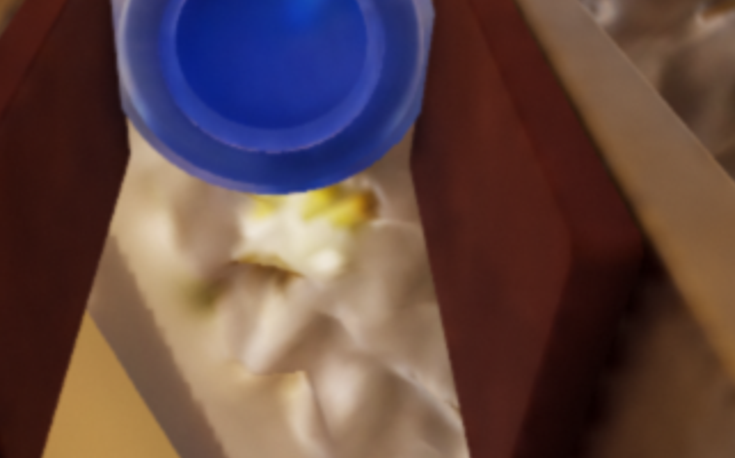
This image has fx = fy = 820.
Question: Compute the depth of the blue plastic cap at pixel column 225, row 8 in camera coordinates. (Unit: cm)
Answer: Close to 7.3 cm.

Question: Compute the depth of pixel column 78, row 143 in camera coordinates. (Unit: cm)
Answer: Close to 5.9 cm.

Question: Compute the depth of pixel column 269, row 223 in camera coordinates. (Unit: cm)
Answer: Close to 11.6 cm.

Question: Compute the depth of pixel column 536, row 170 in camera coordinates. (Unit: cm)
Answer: Close to 4.3 cm.

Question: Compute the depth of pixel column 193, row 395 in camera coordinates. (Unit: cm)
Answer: Close to 12.5 cm.

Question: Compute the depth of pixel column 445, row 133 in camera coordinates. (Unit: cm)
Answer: Close to 6.6 cm.

